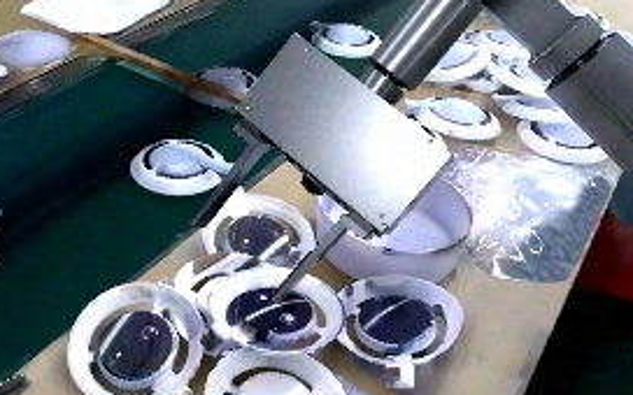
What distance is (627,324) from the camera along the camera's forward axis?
1.999 metres

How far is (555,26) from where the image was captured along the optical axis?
63.2cm

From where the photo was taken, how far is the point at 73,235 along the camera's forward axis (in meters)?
0.871

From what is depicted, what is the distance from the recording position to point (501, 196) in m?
0.984

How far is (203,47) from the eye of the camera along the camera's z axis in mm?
1351

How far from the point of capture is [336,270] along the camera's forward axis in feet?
2.833

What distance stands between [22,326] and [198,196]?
308mm

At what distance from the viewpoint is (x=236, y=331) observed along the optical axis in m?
0.708

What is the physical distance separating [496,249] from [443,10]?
0.411 m

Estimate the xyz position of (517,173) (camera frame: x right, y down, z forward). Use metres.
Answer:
(0.267, -0.034, 1.037)

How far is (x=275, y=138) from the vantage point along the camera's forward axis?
609 mm

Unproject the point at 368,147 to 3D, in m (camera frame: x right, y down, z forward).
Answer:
(0.039, -0.040, 0.592)

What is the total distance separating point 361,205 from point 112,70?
0.792 m

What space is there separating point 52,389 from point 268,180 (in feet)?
1.412

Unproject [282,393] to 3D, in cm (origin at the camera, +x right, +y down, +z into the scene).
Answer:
(-3.3, 17.9, 67.0)

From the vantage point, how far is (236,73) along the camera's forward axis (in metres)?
1.217
